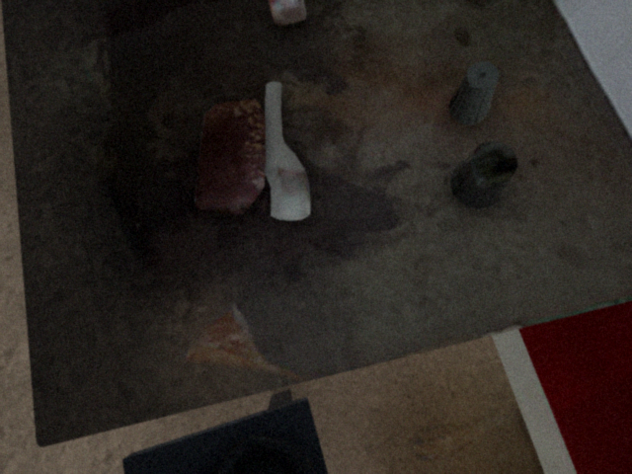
how far away is the grey ribbed cylinder near x=463, y=102 from the camera in this shot
In mm, please. -> 328 millimetres.
how far away is the surface at x=600, y=434 from the camera in this shot
In mm, please. -> 663 millimetres.
how far away is the reddish-brown block near x=240, y=135 from the camera in this shot
In mm, please. -> 356 millimetres.
how far away is the surface at x=598, y=364 from the camera in this shot
In mm, please. -> 628 millimetres.
how far away is the surface at x=529, y=356 from the camera in this shot
In mm, please. -> 803 millimetres.
